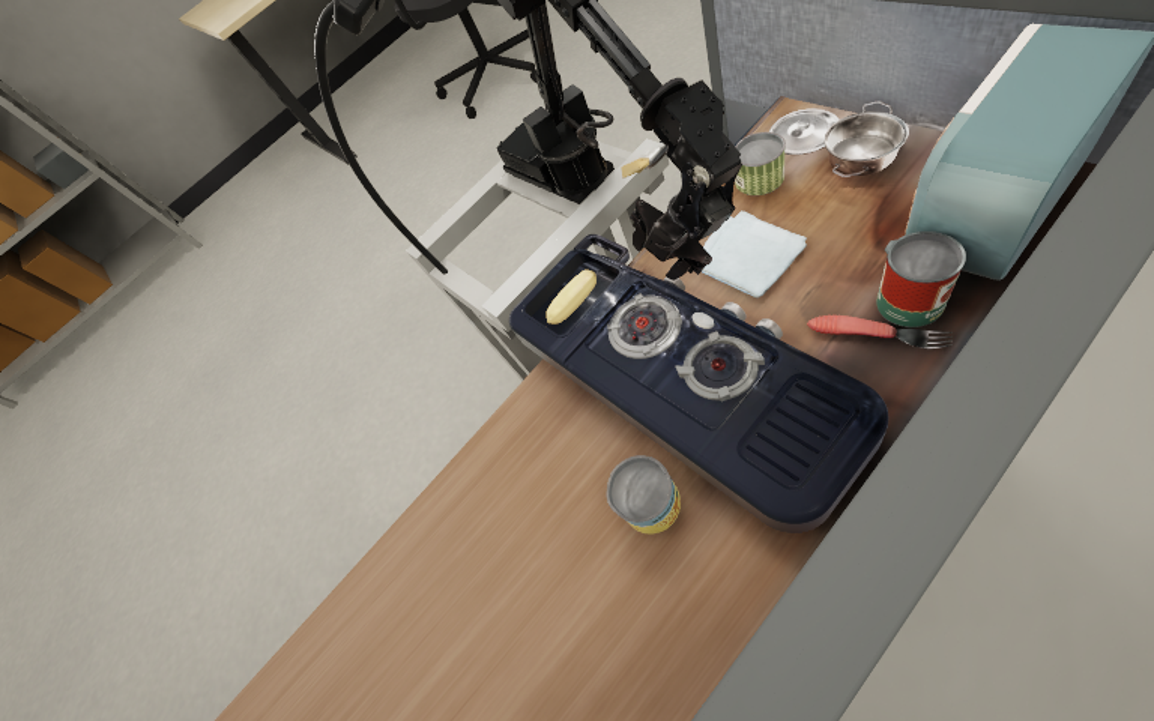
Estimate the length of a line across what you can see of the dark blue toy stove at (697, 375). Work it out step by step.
Physical size: about 18.2 cm
Endpoints: (650, 439), (745, 313)
Apparent size = sqrt((745 - 650)^2 + (439 - 313)^2) = 158 px
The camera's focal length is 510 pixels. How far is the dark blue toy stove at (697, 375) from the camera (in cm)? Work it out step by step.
Depth = focal length * physical size / apparent size = 510 * 18.2 / 158 = 58.7 cm
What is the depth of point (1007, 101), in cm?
44.9
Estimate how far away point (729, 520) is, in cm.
49.4
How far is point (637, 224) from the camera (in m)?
0.549
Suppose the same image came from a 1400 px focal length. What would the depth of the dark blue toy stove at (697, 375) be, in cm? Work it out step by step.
Depth = focal length * physical size / apparent size = 1400 * 18.2 / 158 = 161.3 cm
